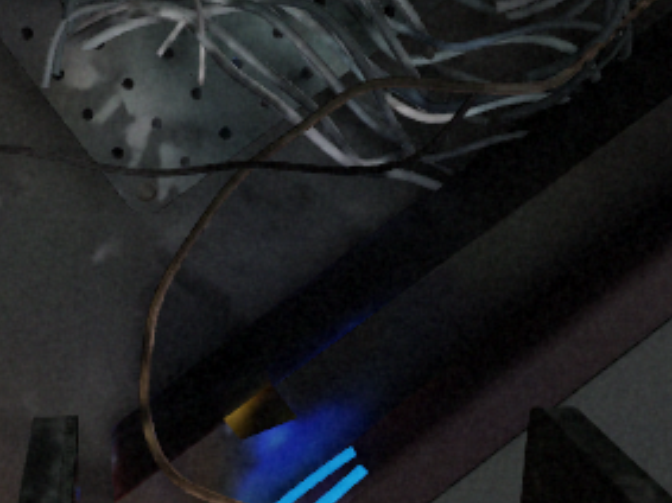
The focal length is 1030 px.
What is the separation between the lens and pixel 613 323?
0.48 m

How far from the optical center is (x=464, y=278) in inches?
19.75

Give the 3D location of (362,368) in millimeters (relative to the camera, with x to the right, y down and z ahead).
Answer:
(11, 56, 501)

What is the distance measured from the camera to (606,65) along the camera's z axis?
22.85 inches

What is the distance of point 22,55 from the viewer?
503mm

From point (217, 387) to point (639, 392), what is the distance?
19.6 centimetres

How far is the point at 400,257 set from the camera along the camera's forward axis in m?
0.53

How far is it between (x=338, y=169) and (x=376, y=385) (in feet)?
0.36

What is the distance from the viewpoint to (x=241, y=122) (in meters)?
0.54

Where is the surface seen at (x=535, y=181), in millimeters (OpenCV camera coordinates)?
(89, -32, 511)

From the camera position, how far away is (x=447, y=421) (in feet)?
1.55

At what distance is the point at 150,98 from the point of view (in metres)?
0.52

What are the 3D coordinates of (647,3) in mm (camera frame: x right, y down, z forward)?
(152, -125, 568)

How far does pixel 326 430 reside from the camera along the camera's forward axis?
50.5 cm

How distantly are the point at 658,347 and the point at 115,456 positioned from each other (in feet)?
0.87
